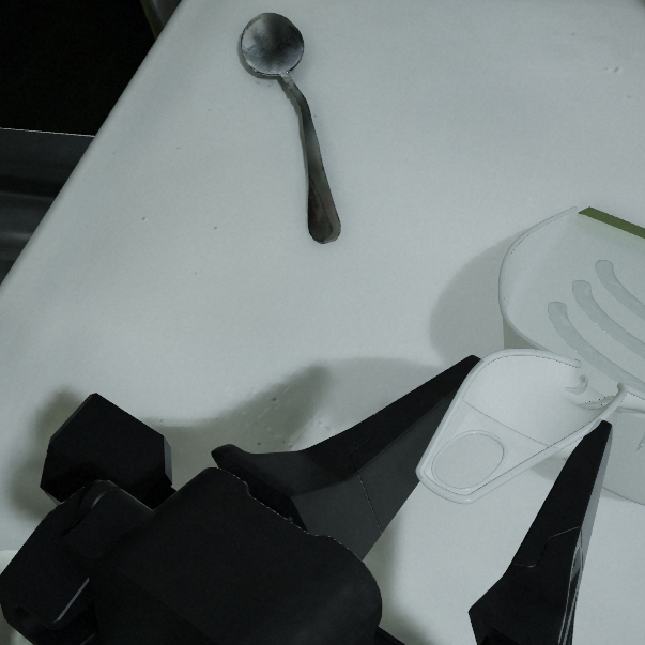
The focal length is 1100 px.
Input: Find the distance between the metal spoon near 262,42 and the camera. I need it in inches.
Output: 26.7 inches
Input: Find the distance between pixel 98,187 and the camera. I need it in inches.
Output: 25.3 inches
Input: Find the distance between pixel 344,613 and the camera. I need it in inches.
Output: 7.8 inches
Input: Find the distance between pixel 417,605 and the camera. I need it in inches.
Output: 17.9 inches
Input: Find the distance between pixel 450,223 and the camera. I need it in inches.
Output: 22.5 inches
